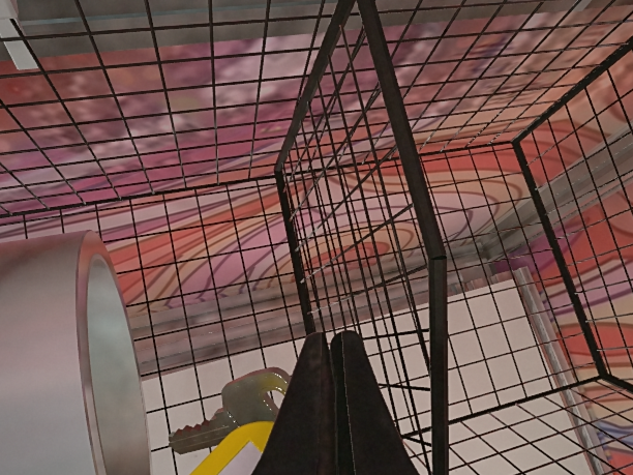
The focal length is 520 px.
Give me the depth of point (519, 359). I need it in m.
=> 0.499 meters.
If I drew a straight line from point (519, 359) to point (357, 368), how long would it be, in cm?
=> 46.6 centimeters.
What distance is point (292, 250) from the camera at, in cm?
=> 20.7 centimeters.
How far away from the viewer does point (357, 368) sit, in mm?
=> 85 millimeters.
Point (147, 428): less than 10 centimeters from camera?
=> No.
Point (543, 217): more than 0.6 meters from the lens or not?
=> No.
